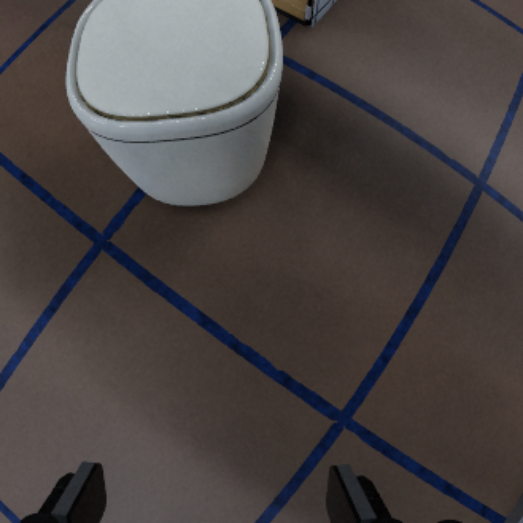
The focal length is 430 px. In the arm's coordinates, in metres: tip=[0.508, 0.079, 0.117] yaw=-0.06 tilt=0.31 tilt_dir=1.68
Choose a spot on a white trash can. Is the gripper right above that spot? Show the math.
White trash can: pixel (150, 86)
Spot straight below the gripper: (233, 421)
Offset right in the picture ≈ -0.039 m
Offset up in the picture ≈ 0.191 m
Picture right, in the arm's axes = (cos(yaw), sin(yaw)) = (cos(-0.06), sin(-0.06)) = (0.998, -0.060)
Picture up, in the arm's axes = (-sin(yaw), cos(yaw)) = (0.060, 0.998)
Move = offset right * picture right + offset up * picture up = -0.039 * (0.998, -0.060) + 0.191 * (0.060, 0.998) = (-0.027, 0.193) m
Target = tip + move = (0.508, 0.079) + (-0.027, 0.193) = (0.481, 0.272) m
Distance to move = sqrt((-0.027)^2 + 0.193^2) = 0.195 m
Lined up (within 0.02 m)? 0.195 >= 0.02, so no
